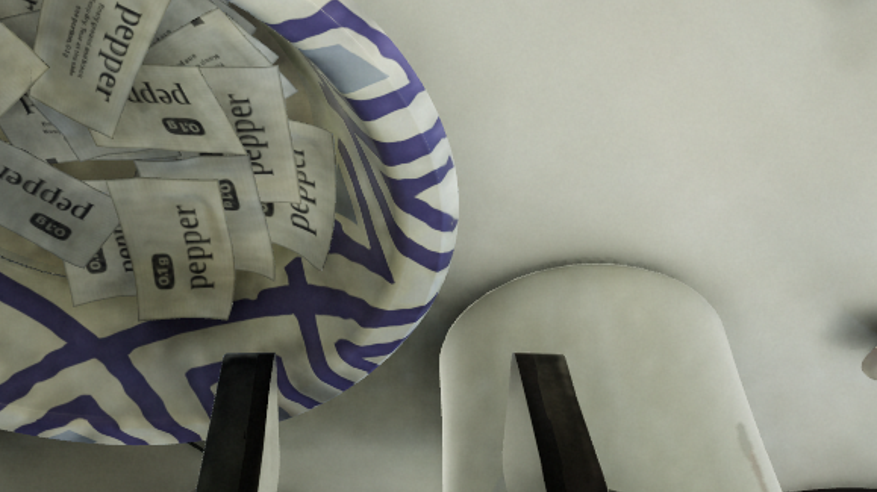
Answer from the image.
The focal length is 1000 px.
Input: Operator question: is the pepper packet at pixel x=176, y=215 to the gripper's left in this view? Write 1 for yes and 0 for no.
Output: 1
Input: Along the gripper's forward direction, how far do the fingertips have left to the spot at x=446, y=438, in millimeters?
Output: about 77 mm
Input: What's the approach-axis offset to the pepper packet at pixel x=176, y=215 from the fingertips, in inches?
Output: about 3.4 in
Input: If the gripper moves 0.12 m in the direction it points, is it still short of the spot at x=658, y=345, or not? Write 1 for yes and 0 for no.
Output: 0
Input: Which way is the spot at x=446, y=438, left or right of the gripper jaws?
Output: right
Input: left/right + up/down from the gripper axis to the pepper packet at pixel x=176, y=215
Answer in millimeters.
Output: 45 mm to the left, 16 mm down
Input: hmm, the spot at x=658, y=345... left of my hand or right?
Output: right
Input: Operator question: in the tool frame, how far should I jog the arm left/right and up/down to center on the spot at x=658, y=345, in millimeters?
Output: 65 mm to the right, 42 mm down
